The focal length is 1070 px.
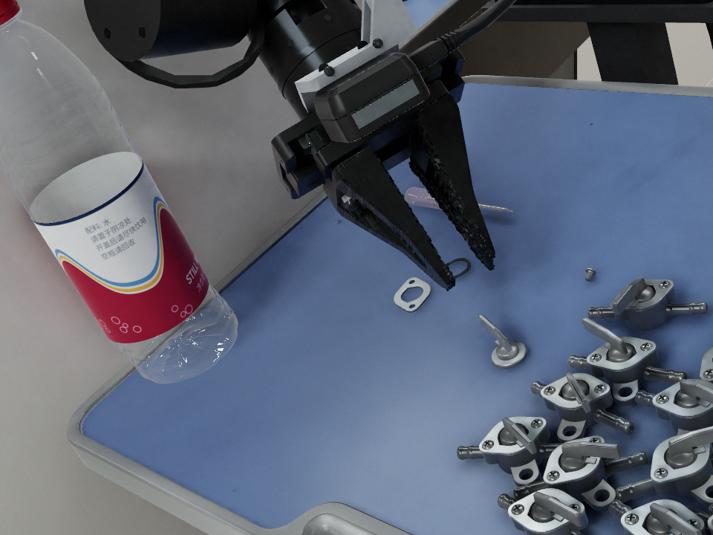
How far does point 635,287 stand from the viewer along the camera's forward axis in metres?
0.488

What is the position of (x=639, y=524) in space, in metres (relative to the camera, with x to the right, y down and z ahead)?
(0.104, 0.095, 0.392)

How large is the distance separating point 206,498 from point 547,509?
181 millimetres

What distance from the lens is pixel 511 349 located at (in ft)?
1.675

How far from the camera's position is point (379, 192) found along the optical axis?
0.503 metres

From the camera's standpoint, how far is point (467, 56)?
1.020 meters

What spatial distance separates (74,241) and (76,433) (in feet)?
0.382

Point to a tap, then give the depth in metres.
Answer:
[691,475], 0.402 metres

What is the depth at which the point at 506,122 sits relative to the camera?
710 mm

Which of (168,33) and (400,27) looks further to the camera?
(168,33)

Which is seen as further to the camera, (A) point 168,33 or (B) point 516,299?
(B) point 516,299

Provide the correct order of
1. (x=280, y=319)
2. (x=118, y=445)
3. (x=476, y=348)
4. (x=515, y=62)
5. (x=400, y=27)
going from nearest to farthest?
(x=400, y=27) → (x=476, y=348) → (x=118, y=445) → (x=280, y=319) → (x=515, y=62)

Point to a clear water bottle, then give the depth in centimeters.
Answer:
[94,185], 53.3 centimeters

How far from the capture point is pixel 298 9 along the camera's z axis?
0.535 metres

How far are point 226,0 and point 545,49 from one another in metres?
0.666

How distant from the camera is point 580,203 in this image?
602 millimetres

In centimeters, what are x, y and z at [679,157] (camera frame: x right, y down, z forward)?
(18.4, -6.3, 60.3)

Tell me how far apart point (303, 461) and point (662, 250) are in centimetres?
20.9

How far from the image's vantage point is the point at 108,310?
0.572m
